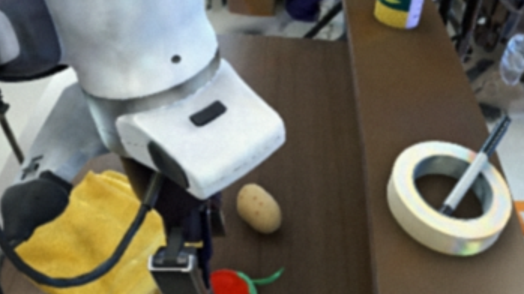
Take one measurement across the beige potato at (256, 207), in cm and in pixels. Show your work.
Physical size ≈ 6.1 cm
Edge pixels: (240, 191), (277, 228)
Apparent size = sqrt((277 - 240)^2 + (228 - 191)^2) = 52 px
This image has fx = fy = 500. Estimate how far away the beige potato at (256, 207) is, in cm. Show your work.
Distance from the camera = focal length * physical size / apparent size = 500 * 6.1 / 52 = 58.7 cm
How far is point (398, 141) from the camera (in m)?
0.481
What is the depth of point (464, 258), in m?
0.391
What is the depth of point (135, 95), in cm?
25.8
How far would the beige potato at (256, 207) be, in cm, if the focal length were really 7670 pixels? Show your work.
Distance from the camera = focal length * physical size / apparent size = 7670 * 6.1 / 52 = 899.8 cm
